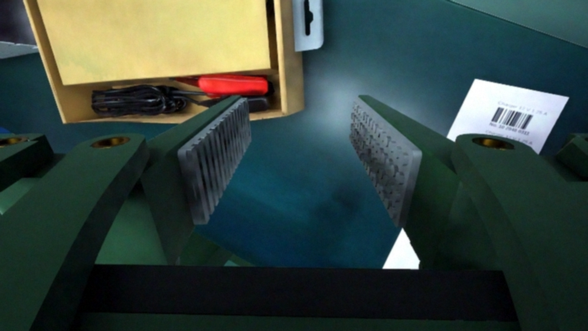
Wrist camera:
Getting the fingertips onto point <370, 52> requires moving 0.066m to the right, 0.028m up and 0.135m forward.
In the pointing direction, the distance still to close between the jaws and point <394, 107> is 0.121m.
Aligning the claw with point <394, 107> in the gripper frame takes 0.091m to the right and 0.020m down.
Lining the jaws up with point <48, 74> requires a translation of 0.264m to the left and 0.007m up.
